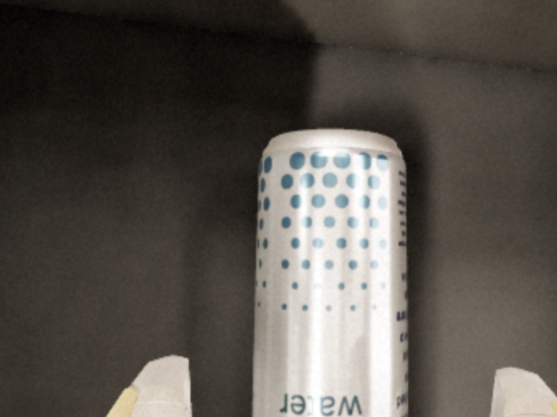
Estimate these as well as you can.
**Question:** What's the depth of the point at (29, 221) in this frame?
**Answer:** 9.9 inches.

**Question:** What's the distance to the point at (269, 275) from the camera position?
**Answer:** 7.6 inches.

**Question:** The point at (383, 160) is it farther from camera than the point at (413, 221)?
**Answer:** No.

